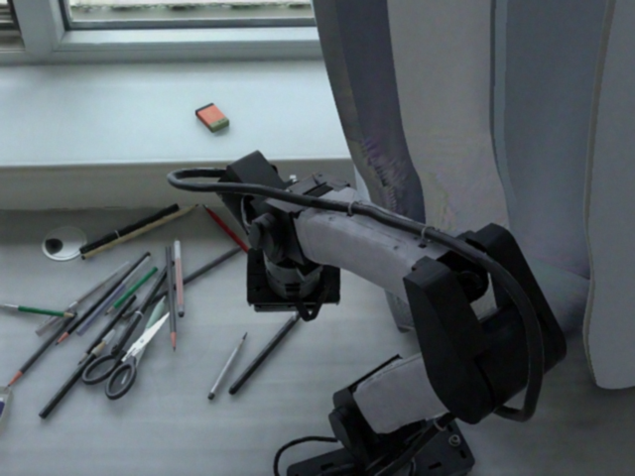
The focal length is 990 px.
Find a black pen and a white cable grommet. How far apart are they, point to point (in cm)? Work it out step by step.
Black pen: pixel (132, 228), depth ≈ 131.3 cm
White cable grommet: pixel (73, 239), depth ≈ 130.8 cm
Offset across the image ≈ 7.7 cm
Depth offset = 131.3 − 130.8 = 0.5 cm
Total distance = √(offset across the image² + depth offset²) = √(7.7² + 0.5²) = 7.7 cm
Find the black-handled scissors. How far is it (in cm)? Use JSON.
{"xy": [147, 336], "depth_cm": 119.1}
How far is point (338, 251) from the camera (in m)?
0.858
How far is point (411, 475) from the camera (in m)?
1.064
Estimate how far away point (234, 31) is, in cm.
137.8
